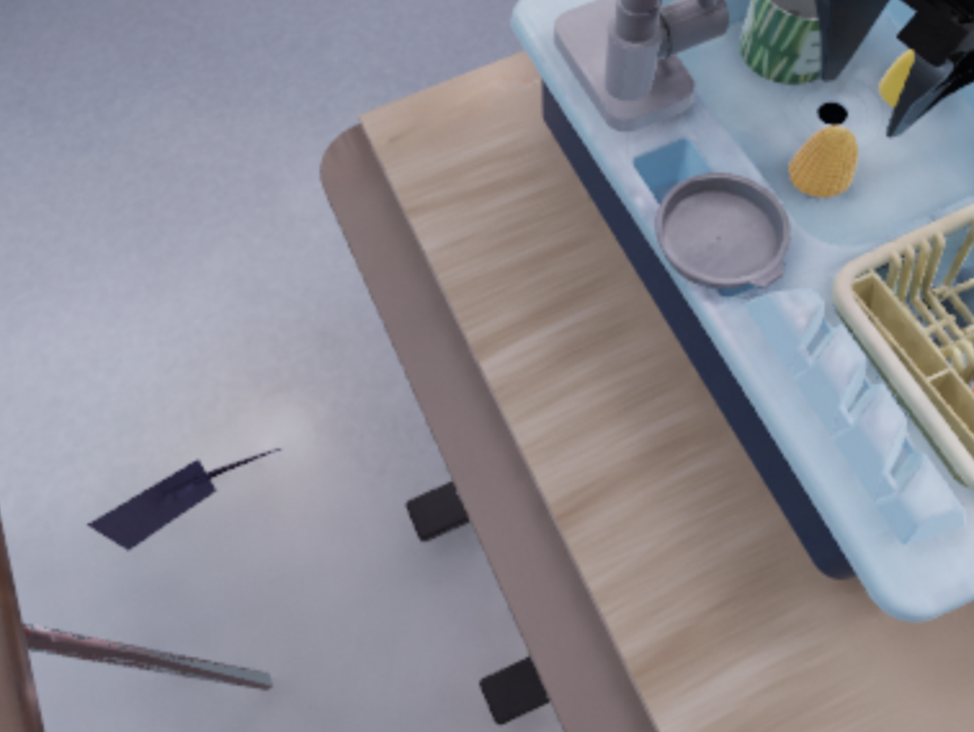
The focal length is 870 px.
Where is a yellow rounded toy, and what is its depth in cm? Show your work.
Location: (838, 145)
Opposite edges: (823, 129), (823, 197)
Apparent span = 197 - 129 = 68 px
Actual span ≈ 4.0 cm
Depth = focal length · actual span / apparent span = 870 · 4.0 / 68 = 51.2 cm
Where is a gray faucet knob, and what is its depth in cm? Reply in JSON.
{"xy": [684, 32], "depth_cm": 44.1}
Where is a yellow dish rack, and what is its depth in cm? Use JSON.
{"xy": [939, 387], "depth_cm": 41.8}
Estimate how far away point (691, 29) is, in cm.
44.1
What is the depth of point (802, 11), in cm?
56.6
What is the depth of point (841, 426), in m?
0.39
